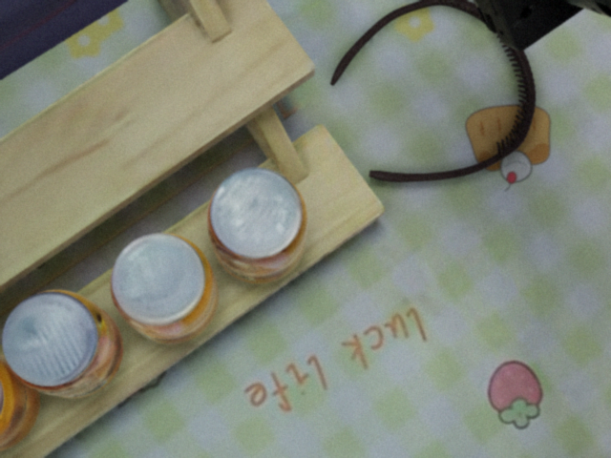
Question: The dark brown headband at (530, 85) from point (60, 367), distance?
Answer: 40.6 cm

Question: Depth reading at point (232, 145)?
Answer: 83.5 cm

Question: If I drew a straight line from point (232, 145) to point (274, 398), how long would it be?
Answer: 18.9 cm

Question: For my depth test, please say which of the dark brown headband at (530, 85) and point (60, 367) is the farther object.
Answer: the dark brown headband at (530, 85)

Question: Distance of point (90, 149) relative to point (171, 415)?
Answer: 21.2 cm

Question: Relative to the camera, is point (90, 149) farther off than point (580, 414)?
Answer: nope

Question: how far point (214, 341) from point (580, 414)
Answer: 26.8 cm

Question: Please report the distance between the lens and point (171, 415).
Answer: 79.6 cm

